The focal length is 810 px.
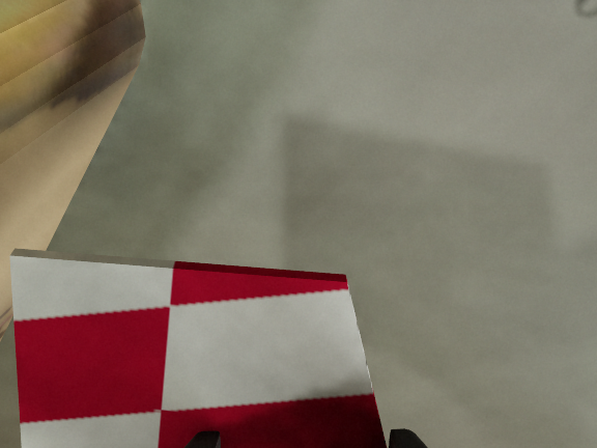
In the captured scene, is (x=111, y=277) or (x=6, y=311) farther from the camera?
(x=6, y=311)

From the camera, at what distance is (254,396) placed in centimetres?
10.8

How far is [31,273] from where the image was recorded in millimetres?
100

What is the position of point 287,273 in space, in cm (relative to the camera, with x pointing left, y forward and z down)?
(0.1, 10.1, 0.6)

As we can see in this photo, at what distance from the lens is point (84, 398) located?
108 millimetres

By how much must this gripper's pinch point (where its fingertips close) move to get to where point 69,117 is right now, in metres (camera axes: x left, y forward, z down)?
(0.037, 0.012, -0.051)

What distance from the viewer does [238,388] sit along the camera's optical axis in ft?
0.351

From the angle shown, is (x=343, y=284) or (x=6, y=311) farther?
(x=6, y=311)

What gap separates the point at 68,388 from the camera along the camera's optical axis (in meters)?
0.107

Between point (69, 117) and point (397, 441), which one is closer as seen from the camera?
point (397, 441)

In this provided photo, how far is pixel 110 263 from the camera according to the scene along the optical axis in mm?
99

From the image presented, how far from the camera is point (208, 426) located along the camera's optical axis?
0.110 meters

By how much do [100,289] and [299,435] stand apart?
3.4cm

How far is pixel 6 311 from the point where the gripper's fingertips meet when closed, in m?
0.095

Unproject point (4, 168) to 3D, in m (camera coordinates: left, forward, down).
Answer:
(0.042, 0.114, -0.008)

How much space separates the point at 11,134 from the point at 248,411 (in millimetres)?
50

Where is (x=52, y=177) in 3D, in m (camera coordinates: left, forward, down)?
(0.043, 0.141, -0.008)

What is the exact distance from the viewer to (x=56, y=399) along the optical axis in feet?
0.354

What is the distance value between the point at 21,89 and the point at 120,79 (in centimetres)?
3.1

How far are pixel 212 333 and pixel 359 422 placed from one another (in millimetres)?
24

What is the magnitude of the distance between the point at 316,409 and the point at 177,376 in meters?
0.019

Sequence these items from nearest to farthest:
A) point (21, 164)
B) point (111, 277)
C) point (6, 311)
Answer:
point (111, 277) → point (21, 164) → point (6, 311)

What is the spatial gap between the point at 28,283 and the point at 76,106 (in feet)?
0.122

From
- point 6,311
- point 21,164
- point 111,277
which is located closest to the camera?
point 111,277

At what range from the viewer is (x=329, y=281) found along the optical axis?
0.100 m
